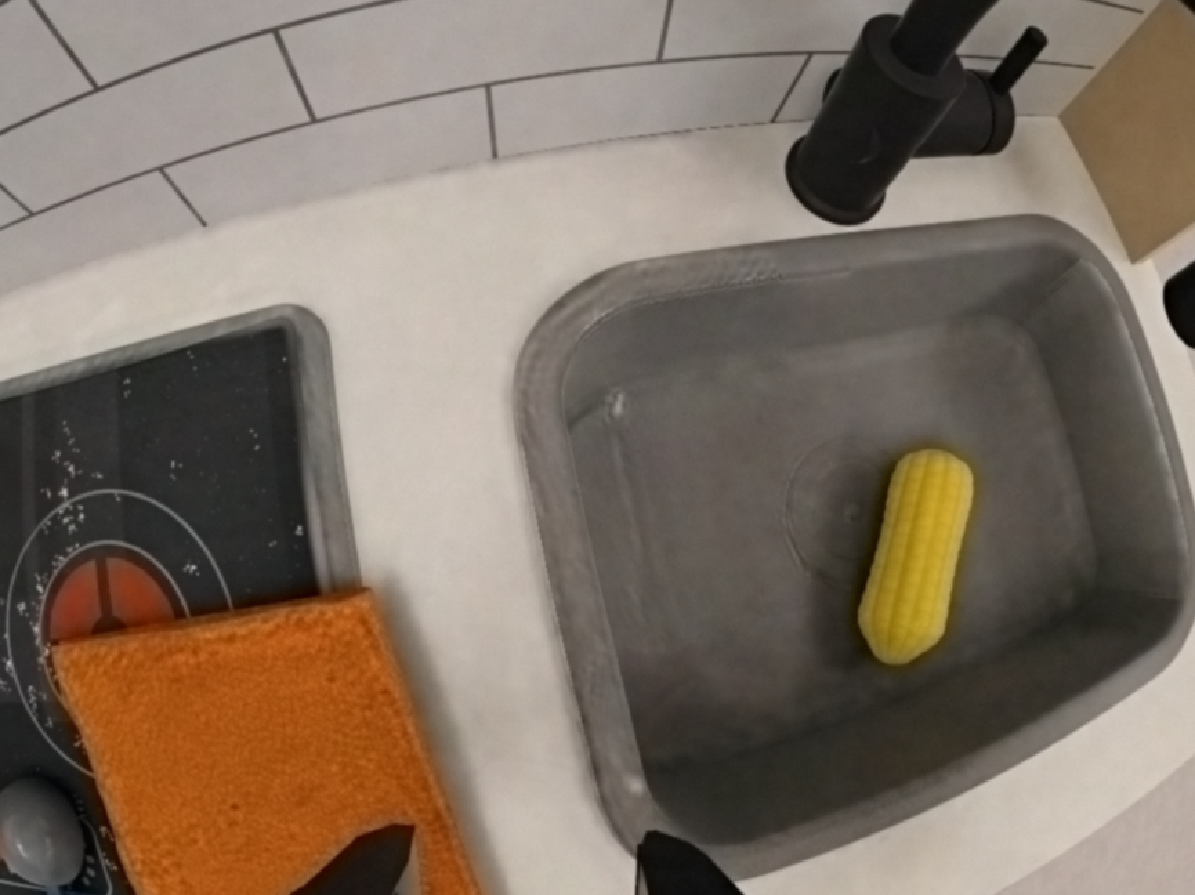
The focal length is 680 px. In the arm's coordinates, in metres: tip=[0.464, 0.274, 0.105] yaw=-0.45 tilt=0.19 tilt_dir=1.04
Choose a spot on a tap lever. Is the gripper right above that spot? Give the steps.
Tap lever: at (1000, 118)
Spot straight below the gripper: (529, 809)
Offset right in the image ~ 0.141 m
Offset up in the image ~ 0.188 m
Image right, in the arm's axes = (cos(yaw), sin(yaw)) = (cos(-0.45), sin(-0.45)) = (0.900, -0.435)
Image up, in the arm's axes = (-sin(yaw), cos(yaw)) = (0.435, 0.900)
Move = offset right * image right + offset up * image up = 0.141 * (0.900, -0.435) + 0.188 * (0.435, 0.900) = (0.209, 0.108) m
Target = tip + move = (0.464, 0.274) + (0.209, 0.108) = (0.673, 0.382) m
Length of the move = sqrt(0.209**2 + 0.108**2) = 0.235 m
Lined up (within 0.02 m)? 0.235 >= 0.02, so no
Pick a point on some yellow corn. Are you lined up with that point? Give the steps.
Yellow corn: at (924, 562)
Spot straight below the gripper: (529, 809)
Offset right in the image ~ 0.135 m
Offset up in the image ~ 0.063 m
Image right, in the arm's axes = (cos(yaw), sin(yaw)) = (cos(-0.45), sin(-0.45)) = (0.900, -0.435)
Image up, in the arm's axes = (-sin(yaw), cos(yaw)) = (0.435, 0.900)
Move = offset right * image right + offset up * image up = 0.135 * (0.900, -0.435) + 0.063 * (0.435, 0.900) = (0.149, -0.002) m
Target = tip + move = (0.464, 0.274) + (0.149, -0.002) = (0.613, 0.272) m
Length of the move = sqrt(0.149**2 + (-0.002)**2) = 0.149 m
Lined up (within 0.02 m)? 0.149 >= 0.02, so no
